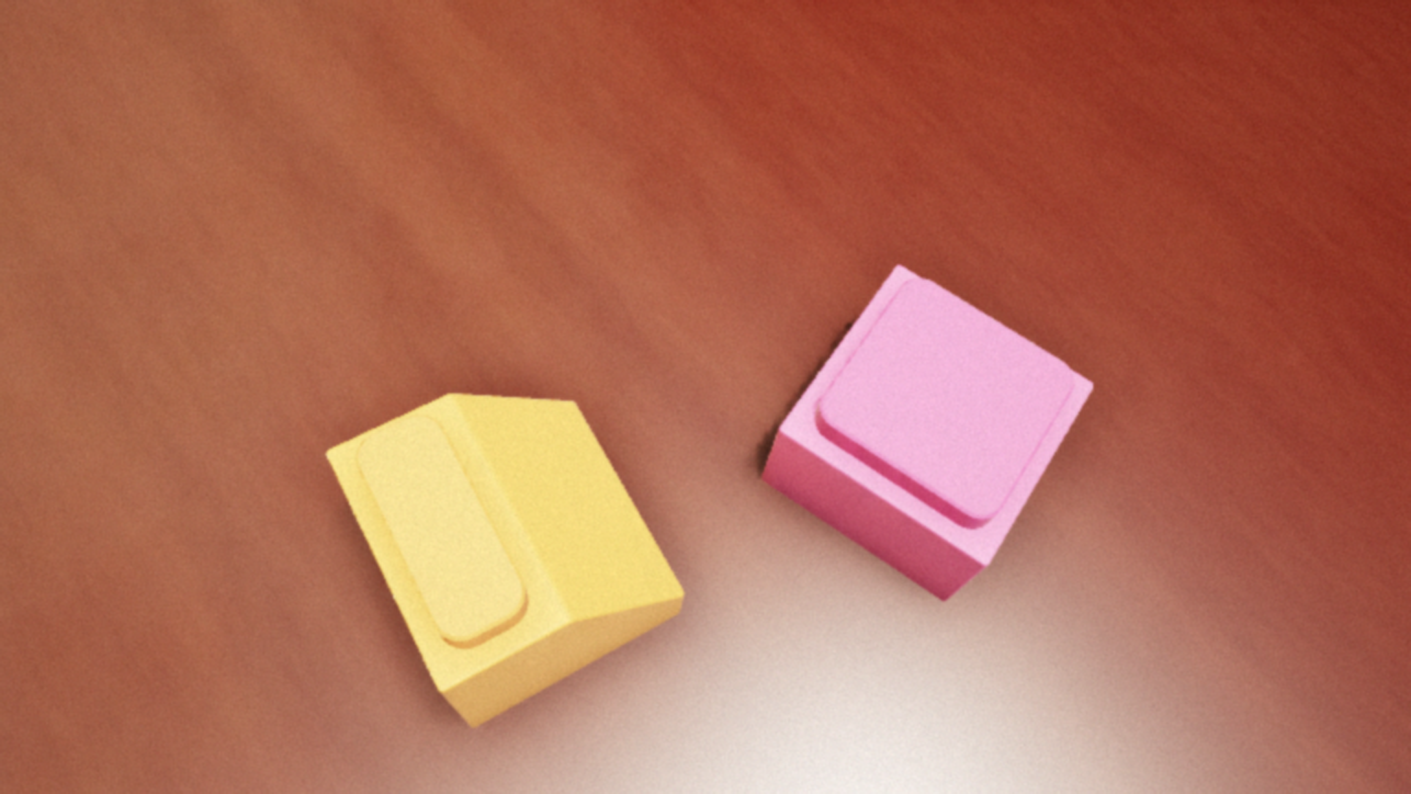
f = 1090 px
<question>closer one? the pink brick located at column 969, row 392 / the yellow sloped brick located at column 513, row 600
Answer in a sentence.</question>
<answer>Of the pink brick located at column 969, row 392 and the yellow sloped brick located at column 513, row 600, nearest the camera position is the yellow sloped brick.</answer>
<question>Next, the distance between the pink brick located at column 969, row 392 and the yellow sloped brick located at column 513, row 600. Reply in plain English.</question>
<answer>Straight-line distance, the pink brick located at column 969, row 392 to the yellow sloped brick located at column 513, row 600: 0.064 m.</answer>
<question>What's the actual width across the pink brick located at column 969, row 392? Answer in a sentence.</question>
<answer>To grasp the pink brick located at column 969, row 392, the gripper must open about 0.031 m.</answer>
